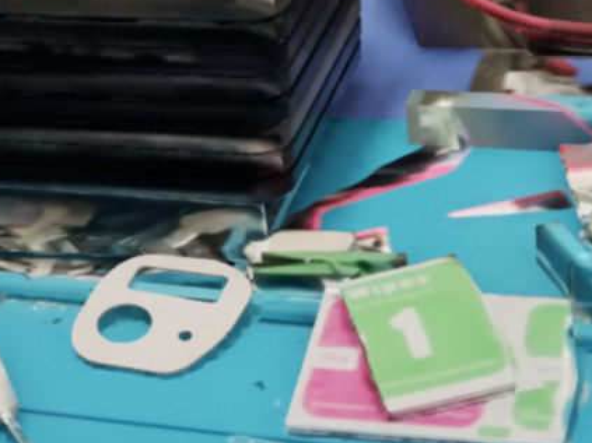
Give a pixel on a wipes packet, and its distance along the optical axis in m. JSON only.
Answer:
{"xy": [533, 355], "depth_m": 0.300}

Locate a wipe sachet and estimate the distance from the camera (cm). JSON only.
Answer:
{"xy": [417, 351], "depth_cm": 30.1}

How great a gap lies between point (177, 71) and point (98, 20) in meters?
0.019

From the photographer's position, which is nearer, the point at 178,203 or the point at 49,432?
the point at 49,432

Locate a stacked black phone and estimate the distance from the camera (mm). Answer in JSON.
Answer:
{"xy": [95, 62], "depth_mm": 340}

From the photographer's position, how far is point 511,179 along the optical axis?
1.175 ft

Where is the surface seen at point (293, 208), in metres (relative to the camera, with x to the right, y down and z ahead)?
(-0.001, -0.003, 0.357)

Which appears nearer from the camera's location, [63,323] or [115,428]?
[115,428]

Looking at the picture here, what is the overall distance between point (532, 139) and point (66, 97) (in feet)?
0.342

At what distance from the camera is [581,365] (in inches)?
11.90

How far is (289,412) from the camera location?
0.295 m

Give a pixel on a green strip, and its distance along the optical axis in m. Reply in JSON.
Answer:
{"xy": [296, 270], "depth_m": 0.323}

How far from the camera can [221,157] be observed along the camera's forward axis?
346 millimetres

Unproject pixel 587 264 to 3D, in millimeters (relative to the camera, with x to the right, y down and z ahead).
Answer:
(56, 8, 313)

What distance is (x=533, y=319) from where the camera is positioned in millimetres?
307

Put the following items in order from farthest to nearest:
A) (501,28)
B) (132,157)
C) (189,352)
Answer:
1. (501,28)
2. (132,157)
3. (189,352)

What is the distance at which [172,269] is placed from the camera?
333 millimetres

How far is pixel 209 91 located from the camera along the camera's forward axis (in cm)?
33.7

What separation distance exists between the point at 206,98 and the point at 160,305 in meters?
0.045

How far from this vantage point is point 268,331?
12.62 inches

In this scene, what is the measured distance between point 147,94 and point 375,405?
0.293ft
